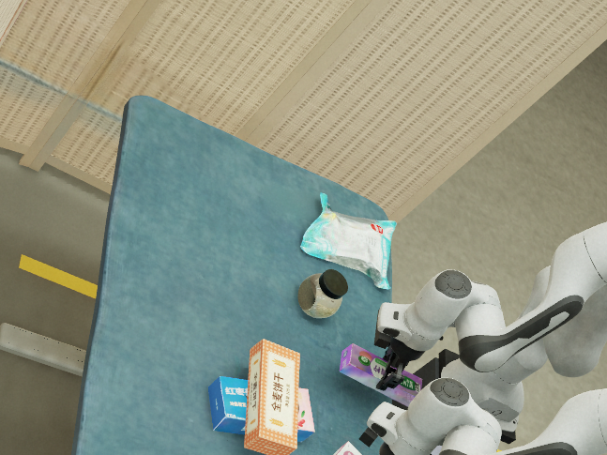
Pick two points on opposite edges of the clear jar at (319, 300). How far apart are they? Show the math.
Physical span ≈ 9.6 cm
Edges: (303, 280), (331, 315)
Span in pixels = √((331 - 303)² + (315 - 280)²) = 45 px
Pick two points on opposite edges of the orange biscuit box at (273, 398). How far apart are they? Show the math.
Physical span ≈ 10.1 cm
Edges: (246, 397), (298, 400)
Span in pixels = √((298 - 246)² + (400 - 397)²) = 52 px
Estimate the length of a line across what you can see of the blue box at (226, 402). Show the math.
Physical span ≈ 10.7 cm
Edges: (225, 432), (228, 377)
Span in pixels = √((228 - 225)² + (432 - 377)²) = 55 px
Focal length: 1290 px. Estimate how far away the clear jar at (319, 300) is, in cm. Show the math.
Depth = focal length · physical span / span in pixels = 1290 · 9.6 / 45 = 275.2 cm
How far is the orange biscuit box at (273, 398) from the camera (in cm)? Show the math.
Depth = focal length · physical span / span in pixels = 1290 · 10.1 / 52 = 250.6 cm
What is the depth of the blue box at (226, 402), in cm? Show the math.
Depth = focal length · physical span / span in pixels = 1290 · 10.7 / 55 = 251.0 cm
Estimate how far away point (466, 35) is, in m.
3.092
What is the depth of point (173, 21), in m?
3.141
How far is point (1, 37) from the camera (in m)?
2.487
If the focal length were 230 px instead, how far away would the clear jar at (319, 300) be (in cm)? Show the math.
Depth = focal length · physical span / span in pixels = 230 · 9.6 / 45 = 49.1 cm
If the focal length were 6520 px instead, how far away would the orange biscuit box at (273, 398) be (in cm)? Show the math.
Depth = focal length · physical span / span in pixels = 6520 · 10.1 / 52 = 1266.4 cm
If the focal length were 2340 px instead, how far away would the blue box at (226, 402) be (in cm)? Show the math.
Depth = focal length · physical span / span in pixels = 2340 · 10.7 / 55 = 455.2 cm
